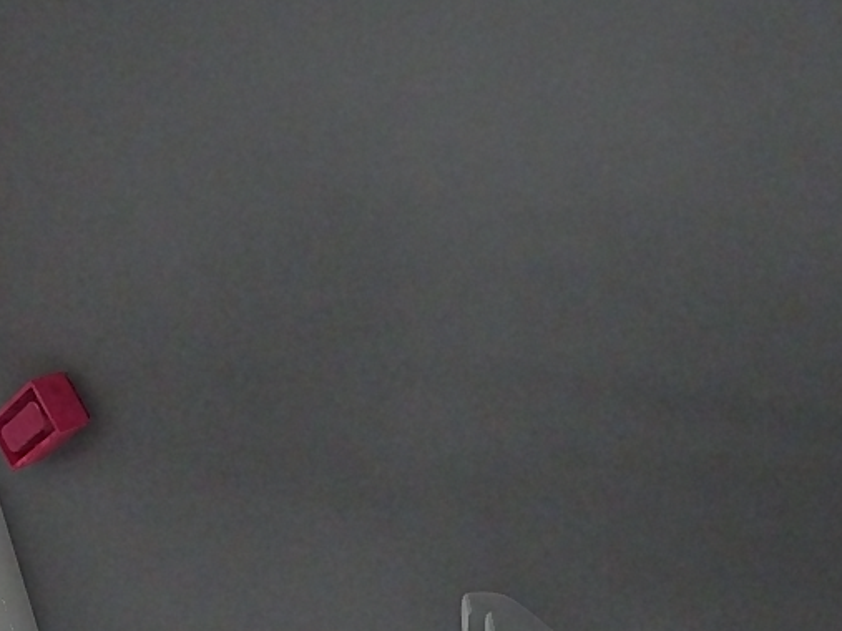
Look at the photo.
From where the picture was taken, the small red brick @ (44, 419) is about 20.1 cm away.
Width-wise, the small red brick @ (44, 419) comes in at 1.8 cm.
